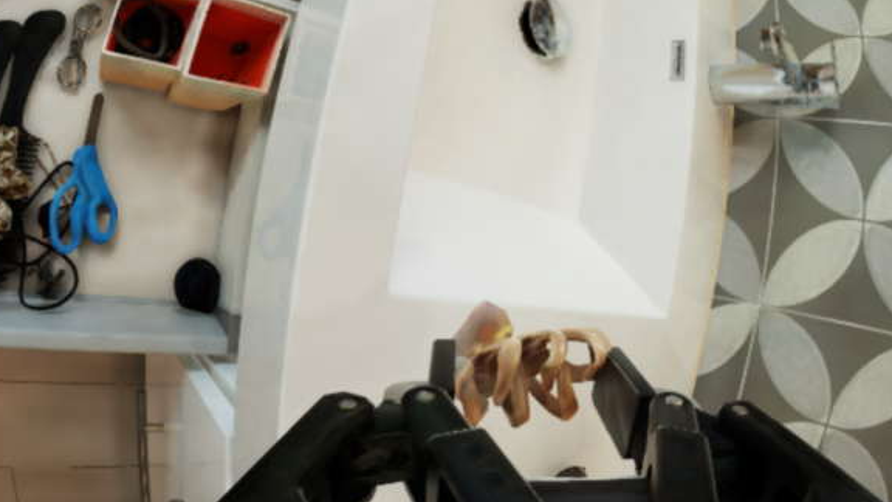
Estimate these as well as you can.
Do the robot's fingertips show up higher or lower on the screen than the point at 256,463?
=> higher
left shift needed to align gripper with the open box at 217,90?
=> yes
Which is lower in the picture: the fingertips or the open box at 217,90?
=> the fingertips
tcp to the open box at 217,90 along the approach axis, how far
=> 20.5 cm
